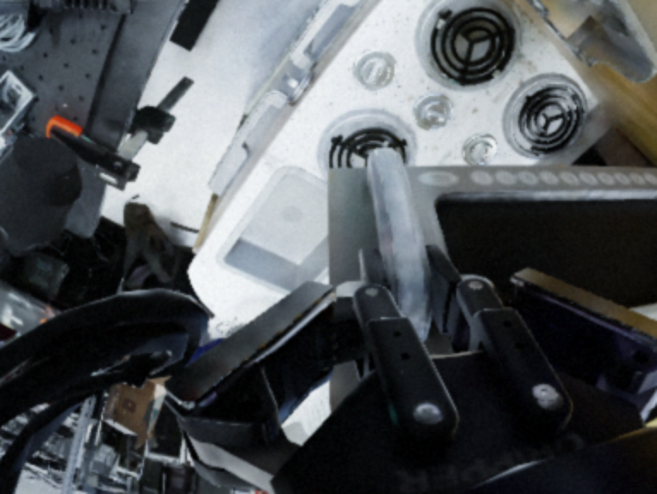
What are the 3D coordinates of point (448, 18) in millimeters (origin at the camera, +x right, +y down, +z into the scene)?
(135, -258, 384)

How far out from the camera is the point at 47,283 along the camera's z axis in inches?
43.34

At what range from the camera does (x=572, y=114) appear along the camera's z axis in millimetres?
451

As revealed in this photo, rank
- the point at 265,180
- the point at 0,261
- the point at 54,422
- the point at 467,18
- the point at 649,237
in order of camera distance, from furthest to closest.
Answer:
the point at 0,261 → the point at 265,180 → the point at 467,18 → the point at 649,237 → the point at 54,422

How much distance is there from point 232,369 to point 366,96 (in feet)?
1.45

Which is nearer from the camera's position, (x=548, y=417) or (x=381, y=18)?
(x=548, y=417)

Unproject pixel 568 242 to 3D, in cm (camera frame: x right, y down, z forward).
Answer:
(13.9, -0.1, 20.2)

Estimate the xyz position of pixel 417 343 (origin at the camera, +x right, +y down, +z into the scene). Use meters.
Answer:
(0.021, 0.023, 0.090)

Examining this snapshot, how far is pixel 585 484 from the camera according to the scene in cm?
3.1

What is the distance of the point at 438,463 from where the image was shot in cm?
6.4

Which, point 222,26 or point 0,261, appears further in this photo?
point 0,261

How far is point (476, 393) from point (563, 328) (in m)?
0.05

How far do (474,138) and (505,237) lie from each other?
0.34 meters

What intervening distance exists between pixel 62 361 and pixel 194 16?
3.375 ft

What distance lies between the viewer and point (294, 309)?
107 mm

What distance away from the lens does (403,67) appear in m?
0.44

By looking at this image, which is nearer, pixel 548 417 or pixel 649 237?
pixel 548 417

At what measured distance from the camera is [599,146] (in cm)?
49.1

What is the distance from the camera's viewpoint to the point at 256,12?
2.851 ft

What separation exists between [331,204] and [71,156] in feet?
0.55

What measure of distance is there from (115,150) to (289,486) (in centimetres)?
38.8

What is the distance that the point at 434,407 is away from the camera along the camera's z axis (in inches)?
2.75

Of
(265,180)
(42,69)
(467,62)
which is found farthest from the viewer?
(265,180)
